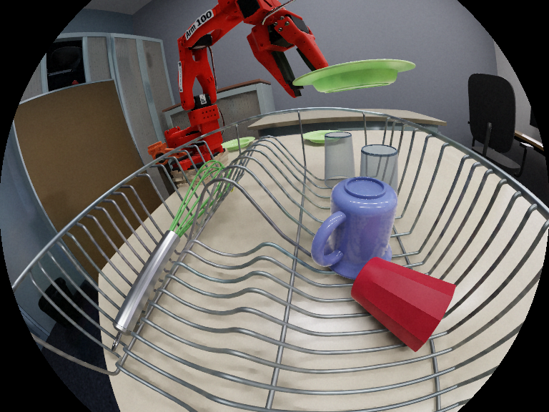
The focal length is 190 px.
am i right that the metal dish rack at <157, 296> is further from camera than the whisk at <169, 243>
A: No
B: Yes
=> A
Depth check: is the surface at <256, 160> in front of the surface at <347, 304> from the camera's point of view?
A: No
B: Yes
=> A
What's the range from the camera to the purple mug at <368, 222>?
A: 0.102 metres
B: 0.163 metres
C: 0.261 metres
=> A
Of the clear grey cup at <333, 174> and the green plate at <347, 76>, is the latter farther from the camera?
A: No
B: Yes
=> A
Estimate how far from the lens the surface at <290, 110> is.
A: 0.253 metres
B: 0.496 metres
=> A
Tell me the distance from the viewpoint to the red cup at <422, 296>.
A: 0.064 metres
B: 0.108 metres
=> A
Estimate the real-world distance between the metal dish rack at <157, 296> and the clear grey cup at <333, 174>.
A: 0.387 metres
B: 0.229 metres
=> B
